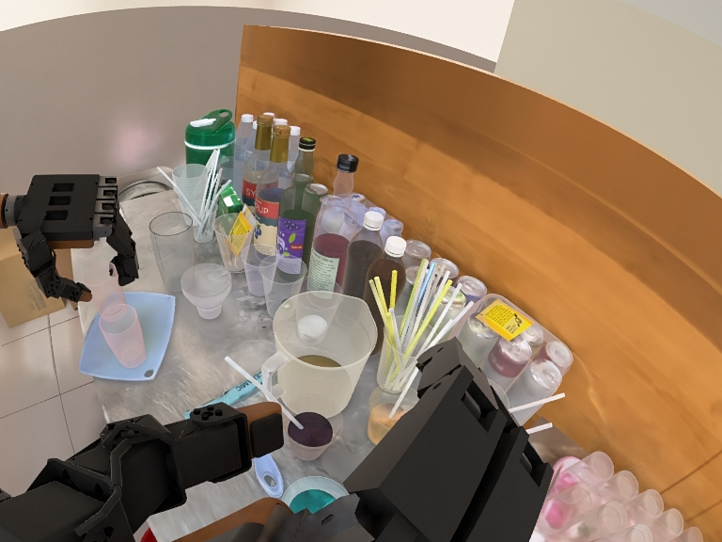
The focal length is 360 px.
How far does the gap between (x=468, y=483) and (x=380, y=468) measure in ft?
0.084

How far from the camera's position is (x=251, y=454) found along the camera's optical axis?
6.57 inches

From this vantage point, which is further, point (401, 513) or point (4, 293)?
point (4, 293)

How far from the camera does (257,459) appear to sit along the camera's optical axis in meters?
0.402

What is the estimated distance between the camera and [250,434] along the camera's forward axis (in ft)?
0.546

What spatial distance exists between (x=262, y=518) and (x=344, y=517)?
0.098ft

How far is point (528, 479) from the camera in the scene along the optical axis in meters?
0.093

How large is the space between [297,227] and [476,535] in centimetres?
58.0

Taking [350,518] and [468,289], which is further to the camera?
[468,289]

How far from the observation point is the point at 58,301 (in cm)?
128.8

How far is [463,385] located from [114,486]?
0.122 m

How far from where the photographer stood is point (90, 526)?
6.7 cm

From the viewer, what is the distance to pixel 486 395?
0.113 m

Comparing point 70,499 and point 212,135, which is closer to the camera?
point 70,499

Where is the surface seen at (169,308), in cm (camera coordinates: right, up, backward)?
(-34.5, -6.7, -57.9)

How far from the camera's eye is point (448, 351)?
143 mm

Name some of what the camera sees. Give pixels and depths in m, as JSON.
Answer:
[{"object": "clear cup", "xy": [165, 241], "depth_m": 0.537}, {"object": "drinking glass", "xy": [130, 334], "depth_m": 0.426}, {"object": "clear measuring jug", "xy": [345, 326], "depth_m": 0.518}, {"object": "yellow packet", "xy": [504, 326], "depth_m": 0.488}]

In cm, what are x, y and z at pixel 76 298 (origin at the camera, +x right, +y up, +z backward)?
(-41.5, -4.1, -40.6)
